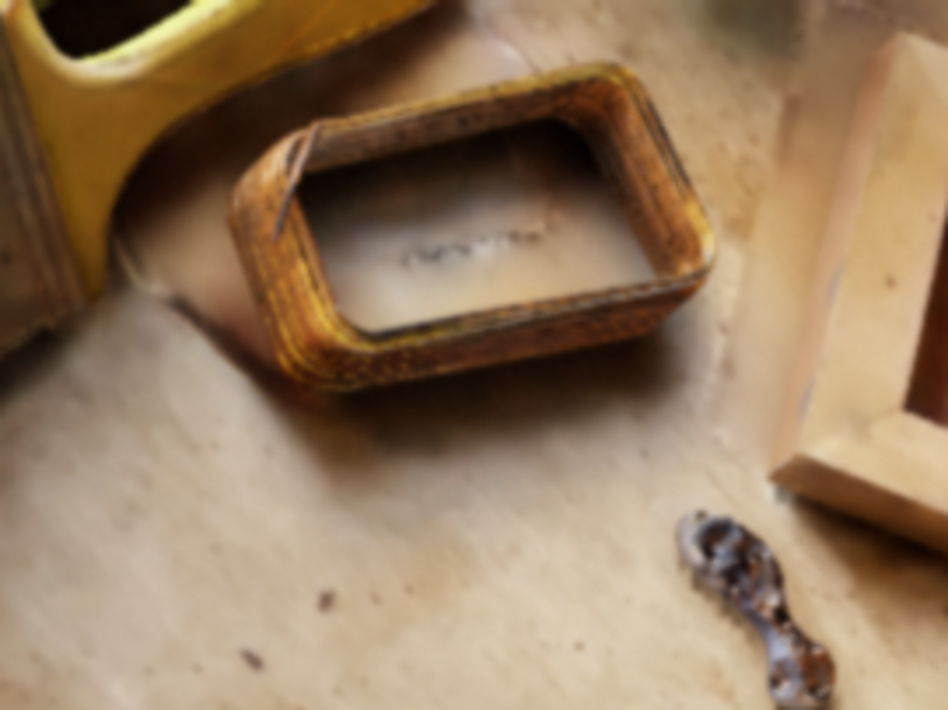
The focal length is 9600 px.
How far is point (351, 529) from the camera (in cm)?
184.5
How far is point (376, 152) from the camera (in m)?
1.869
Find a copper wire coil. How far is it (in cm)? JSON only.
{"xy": [666, 204], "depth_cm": 187.8}
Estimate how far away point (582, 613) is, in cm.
186.0
